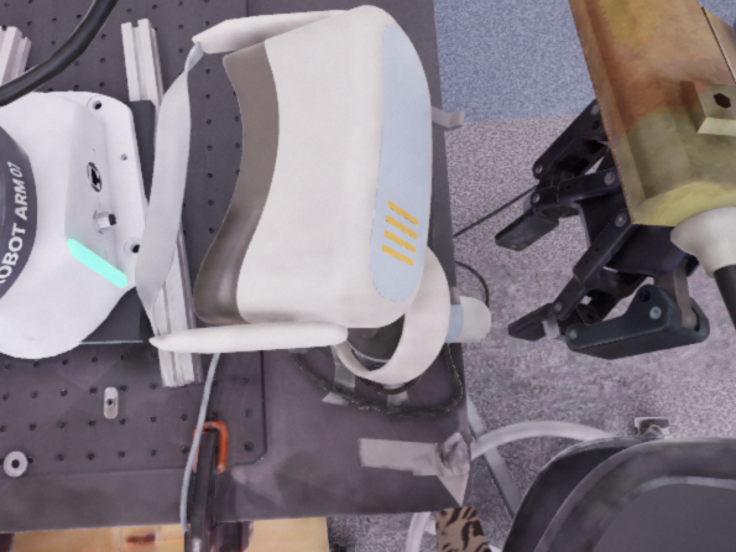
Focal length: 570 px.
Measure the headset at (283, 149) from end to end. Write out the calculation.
Real size ≈ 18.8 cm
Edge pixels: (283, 13), (283, 348)
Size in pixels = 348 - 13 = 335 px
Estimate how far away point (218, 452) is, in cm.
43.1
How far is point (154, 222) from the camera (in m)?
0.358
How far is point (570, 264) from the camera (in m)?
1.277
